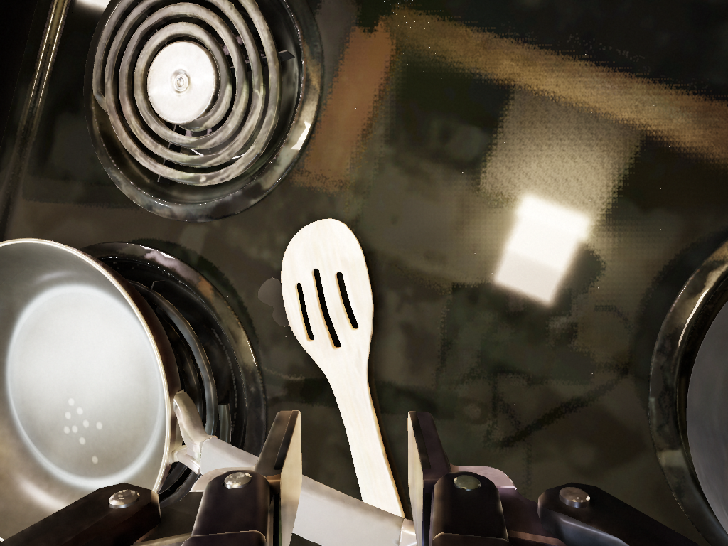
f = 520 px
State the distance between the gripper fingertips and the wooden spatula at <338, 251>. (Unit: mm) Say it as you would aloud. One hundred ninety-one millimetres
Need the left-right offset of the stove burner coil at <184, 66> wrt the fingertips. (Unit: mm) Say it as you would aloud. One hundred sixteen millimetres left
left or right of the jaws: the spot at pixel <716, 479> Right
does the spot at pixel <311, 431> fall within 320 millimetres of gripper tips Yes
In the picture from the camera on the wrist, what's the up/down difference between the stove burner coil at <184, 66> and the gripper's direction line in mm? Say it as you would aloud. One hundred fifty-nine millimetres up
to get to the spot at pixel <620, 472>, which way does the gripper go and how far on each axis
(Unit: mm) Say it as you would aloud. One hundred forty-six millimetres right, eighty-one millimetres down and one hundred forty-two millimetres forward
Still short of the stove burner coil at <184, 66> after the jaws advance 100 millimetres straight ahead? Yes
Tell me how far into the scene the spot at pixel <716, 479> sits, measured from the camera. (Unit: mm) Say it as you would aloud. Two hundred twenty-two millimetres
